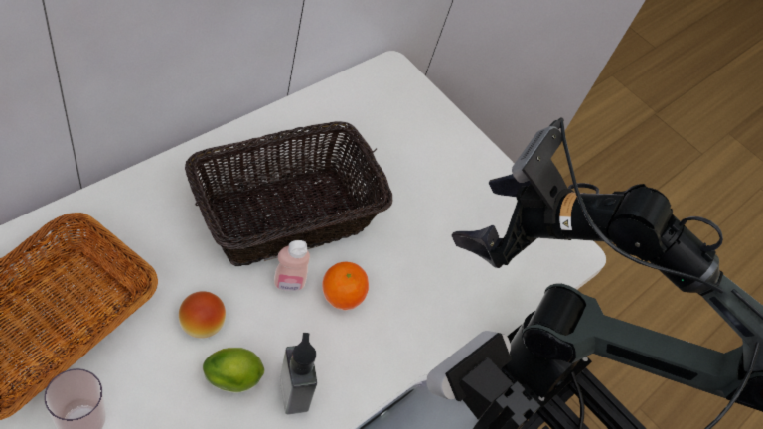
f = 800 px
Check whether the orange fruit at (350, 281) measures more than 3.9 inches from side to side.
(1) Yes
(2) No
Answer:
(2)
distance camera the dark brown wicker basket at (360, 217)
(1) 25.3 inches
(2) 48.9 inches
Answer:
(2)
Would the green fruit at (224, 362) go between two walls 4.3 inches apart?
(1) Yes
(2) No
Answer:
(1)
